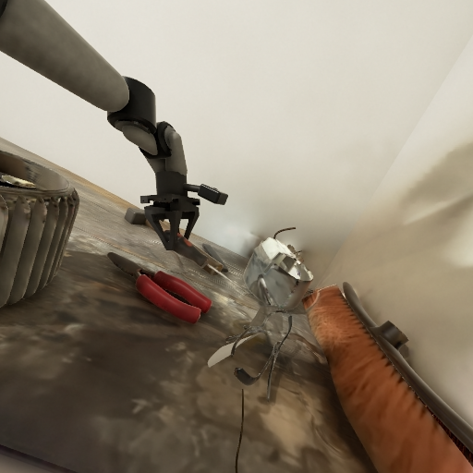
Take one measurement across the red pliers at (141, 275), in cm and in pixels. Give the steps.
Actual size ≈ 18.1 cm
Edges: (107, 255), (204, 313)
Apparent size = √((204 − 107)² + (313 − 255)²) = 113 px
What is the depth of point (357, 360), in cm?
28.4
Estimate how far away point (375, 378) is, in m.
0.252
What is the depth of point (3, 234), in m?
0.164
